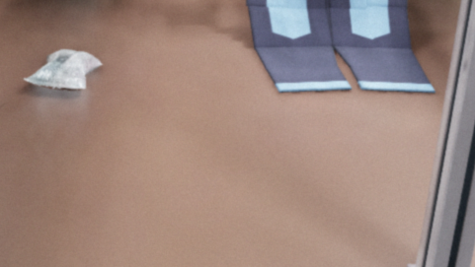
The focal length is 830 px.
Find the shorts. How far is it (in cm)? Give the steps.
Location: (332, 16)
Edges: (249, 20), (408, 20)
Apparent span = 408 - 249 = 159 px
Actual span ≈ 28.2 cm
Depth = focal length * actual span / apparent span = 830 * 28.2 / 159 = 147.2 cm
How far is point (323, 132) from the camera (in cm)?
115.8
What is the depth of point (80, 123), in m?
1.137
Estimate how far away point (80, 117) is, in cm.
115.2
